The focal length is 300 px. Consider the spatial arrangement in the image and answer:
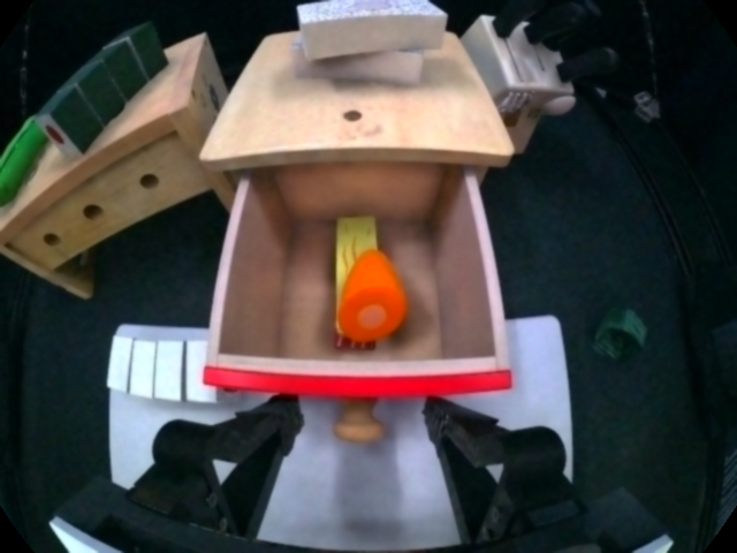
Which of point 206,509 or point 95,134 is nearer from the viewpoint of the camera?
point 206,509

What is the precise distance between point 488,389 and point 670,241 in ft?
1.201

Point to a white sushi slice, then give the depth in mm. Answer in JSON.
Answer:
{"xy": [174, 361], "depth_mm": 145}

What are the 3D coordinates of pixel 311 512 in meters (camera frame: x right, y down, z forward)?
(-0.036, 0.149, 0.146)

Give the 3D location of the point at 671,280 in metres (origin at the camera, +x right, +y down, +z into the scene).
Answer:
(0.343, 0.005, 0.213)

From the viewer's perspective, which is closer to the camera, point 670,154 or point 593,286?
point 593,286

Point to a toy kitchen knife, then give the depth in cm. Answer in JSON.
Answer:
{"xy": [547, 23], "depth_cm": 12.5}

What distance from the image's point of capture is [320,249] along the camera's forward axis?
0.678ft

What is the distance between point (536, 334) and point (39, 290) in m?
0.526

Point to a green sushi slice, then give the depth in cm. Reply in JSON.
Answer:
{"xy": [101, 85], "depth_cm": 9.6}

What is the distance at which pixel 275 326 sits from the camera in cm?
17.4

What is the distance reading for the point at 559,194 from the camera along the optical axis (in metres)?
0.247

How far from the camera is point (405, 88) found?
13.6 cm

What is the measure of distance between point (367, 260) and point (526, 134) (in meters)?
0.210

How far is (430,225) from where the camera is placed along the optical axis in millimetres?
213

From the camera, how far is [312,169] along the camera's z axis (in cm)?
16.5

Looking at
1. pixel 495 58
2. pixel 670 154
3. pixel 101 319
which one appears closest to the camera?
pixel 495 58

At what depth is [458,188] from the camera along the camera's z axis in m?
0.141

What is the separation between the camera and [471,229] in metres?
0.126

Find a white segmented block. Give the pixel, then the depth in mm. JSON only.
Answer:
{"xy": [121, 343], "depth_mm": 147}

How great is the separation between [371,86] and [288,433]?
0.175 metres
